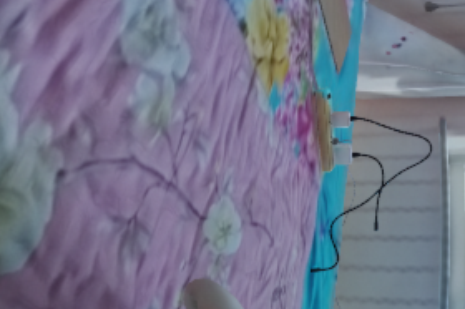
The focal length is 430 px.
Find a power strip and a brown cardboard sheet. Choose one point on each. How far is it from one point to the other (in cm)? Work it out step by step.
Power strip: at (326, 93), depth ≈ 91.5 cm
Brown cardboard sheet: at (331, 4), depth ≈ 103.5 cm
Gap across the image ≈ 25.9 cm
Depth gap = 103.5 - 91.5 = 12.0 cm
Distance = √(gap across the image² + depth gap²) = √(25.9² + 12.0²) = 28.5 cm
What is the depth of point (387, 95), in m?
1.799
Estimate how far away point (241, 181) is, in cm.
56.6
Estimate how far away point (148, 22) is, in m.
0.367
